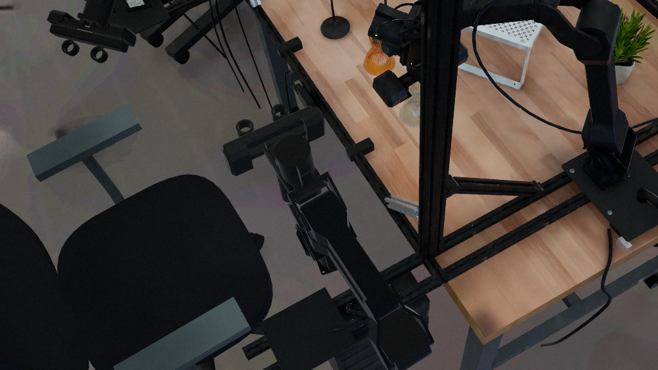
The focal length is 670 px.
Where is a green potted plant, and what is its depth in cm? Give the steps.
Pixel: (623, 43)
Endpoints: (629, 74), (639, 9)
Apparent size = √((639 - 629)² + (74 - 9)²) = 66 px
True size ≈ 12.6 cm
Distance from the camera = focal length · true size / apparent size = 670 · 12.6 / 66 = 127.9 cm
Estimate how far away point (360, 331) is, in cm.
119.2
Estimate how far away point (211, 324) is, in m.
1.299
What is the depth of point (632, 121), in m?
1.343
